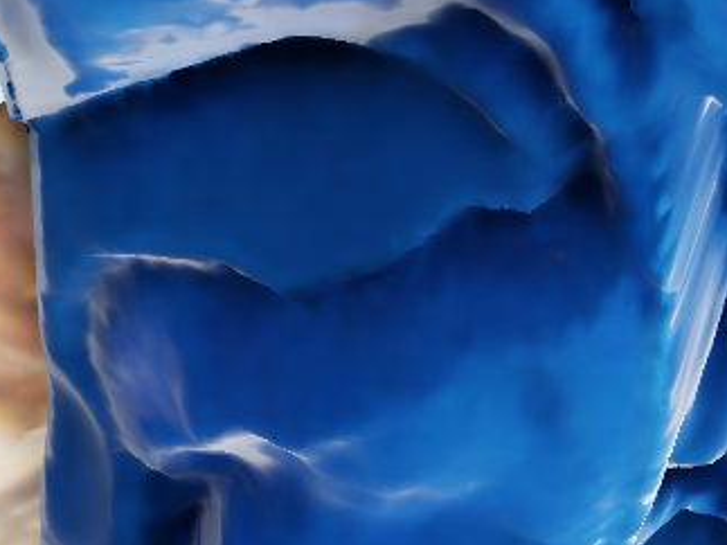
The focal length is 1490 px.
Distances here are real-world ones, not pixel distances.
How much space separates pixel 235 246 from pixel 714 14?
43mm

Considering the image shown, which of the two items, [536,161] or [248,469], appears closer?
[536,161]

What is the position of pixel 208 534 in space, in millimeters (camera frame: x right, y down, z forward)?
(-15, 26, 151)

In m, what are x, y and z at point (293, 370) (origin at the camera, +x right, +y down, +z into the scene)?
(-0.006, 0.008, 0.126)

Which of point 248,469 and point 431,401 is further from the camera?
point 248,469

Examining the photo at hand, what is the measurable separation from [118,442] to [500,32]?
0.190 ft

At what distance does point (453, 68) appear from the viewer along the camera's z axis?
121mm

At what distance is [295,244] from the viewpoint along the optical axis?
12.4 centimetres

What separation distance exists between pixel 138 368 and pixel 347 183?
29mm

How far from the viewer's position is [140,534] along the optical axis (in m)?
0.151

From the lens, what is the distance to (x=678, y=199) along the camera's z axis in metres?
0.117

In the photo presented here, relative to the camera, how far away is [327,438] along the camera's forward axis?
12.2cm

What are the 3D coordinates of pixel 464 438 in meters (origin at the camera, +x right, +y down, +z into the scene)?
(0.008, 0.013, 0.121)

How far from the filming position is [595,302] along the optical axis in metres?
0.120

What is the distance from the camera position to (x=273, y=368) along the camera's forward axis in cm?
12.7

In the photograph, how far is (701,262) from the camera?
0.128m

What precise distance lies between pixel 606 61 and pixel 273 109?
0.098 feet

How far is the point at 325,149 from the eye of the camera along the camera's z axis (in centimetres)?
12.5

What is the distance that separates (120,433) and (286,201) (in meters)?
0.035

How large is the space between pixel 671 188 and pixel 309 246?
3.0 cm
